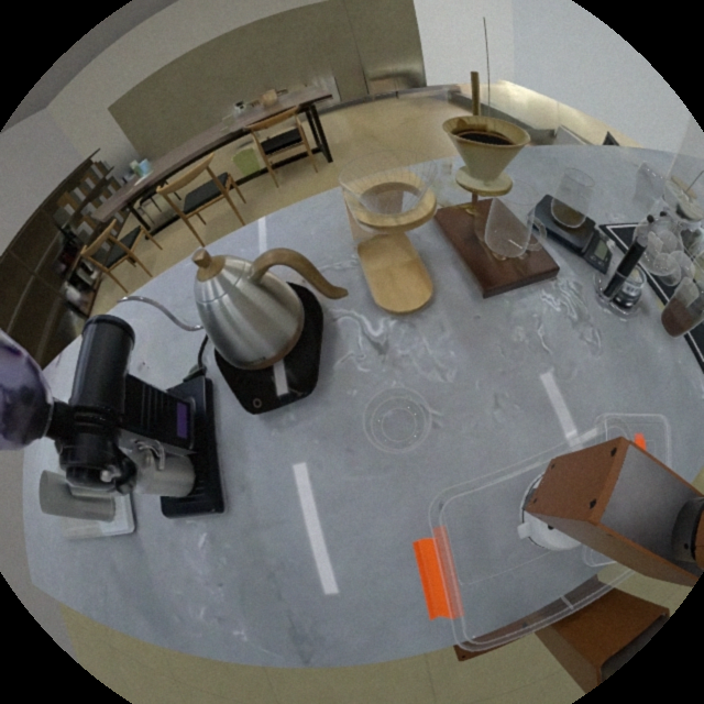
nearest pick (the black coffee grinder at <91, 413>, the small clear glass at <399, 416>) = The black coffee grinder.
front-most of point <35, 419>, the glass server at <504, 237> = Point <35, 419>.
range to the wooden dripper stand at <398, 285> = 44.0 centimetres.
depth to the silver kettle at <250, 340> = 34.7 centimetres.
camera depth of point <135, 421> = 27.8 centimetres.
